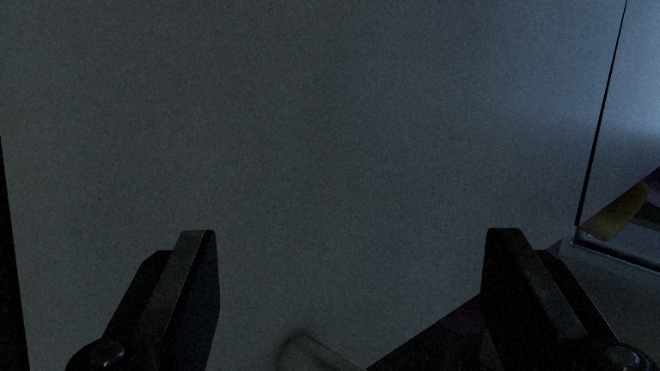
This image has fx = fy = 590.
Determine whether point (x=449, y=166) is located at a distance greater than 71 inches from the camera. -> No
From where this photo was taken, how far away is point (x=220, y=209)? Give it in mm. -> The depth is 691 millimeters.
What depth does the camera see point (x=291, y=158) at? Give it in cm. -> It's about 76 centimeters away.
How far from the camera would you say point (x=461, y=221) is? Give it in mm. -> Close to 1164 millimeters.
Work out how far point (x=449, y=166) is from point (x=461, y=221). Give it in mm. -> Around 149 millimeters.
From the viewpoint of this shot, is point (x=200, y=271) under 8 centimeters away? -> No
